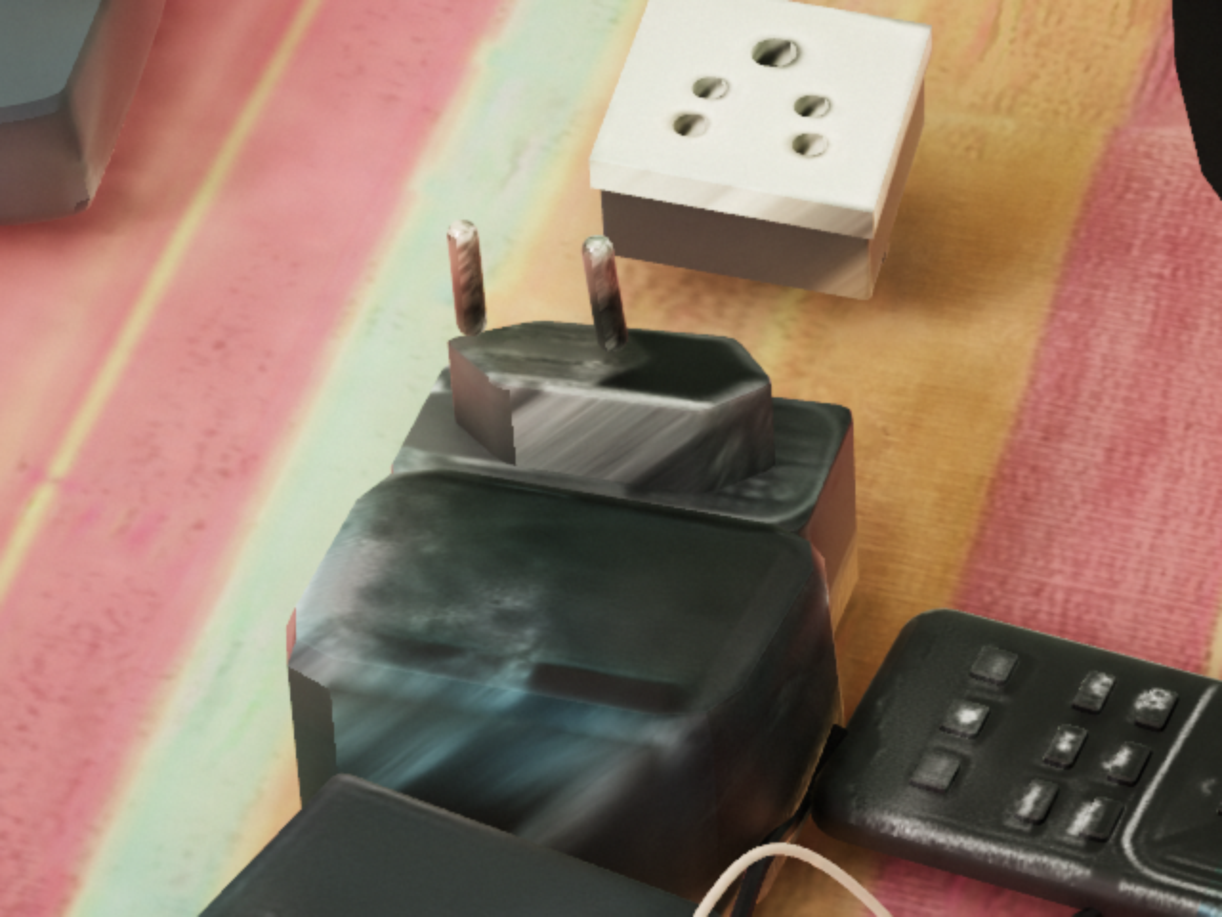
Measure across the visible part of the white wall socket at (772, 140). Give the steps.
True size ≈ 5.1 cm
Endpoints: (607, 111), (912, 165)
Size in the image = √((912 − 607)² + (165 − 111)²) = 310 px
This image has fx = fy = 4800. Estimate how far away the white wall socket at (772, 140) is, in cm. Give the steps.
Depth = focal length × true size ÷ size in the image = 4800 × 5.1 ÷ 310 = 79.0 cm
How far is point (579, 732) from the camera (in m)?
0.659
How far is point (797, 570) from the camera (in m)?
0.674
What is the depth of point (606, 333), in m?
0.693
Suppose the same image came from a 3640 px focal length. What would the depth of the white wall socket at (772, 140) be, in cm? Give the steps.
Depth = focal length × true size ÷ size in the image = 3640 × 5.1 ÷ 310 = 59.9 cm
